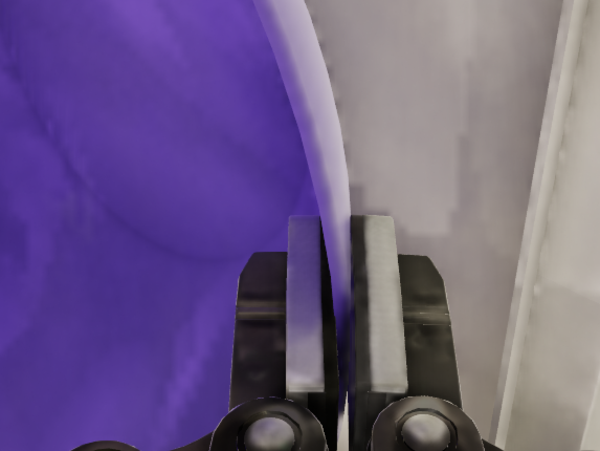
Between point <298, 81> and point <190, 142>, the more distant from the lens is point <190, 142>.
A straight line from point <190, 142> to point <298, 81> would be 10 centimeters long.
As far as I can tell, point <429, 360> is 11 centimeters from the camera.
The segment joining point <139, 178> and point <429, 360> has a length of 13 centimeters.
Of point <361, 450> and point <139, 178>, the one farther from the camera is point <139, 178>.
The distance between the lens and point <372, 360> is 11 centimeters.
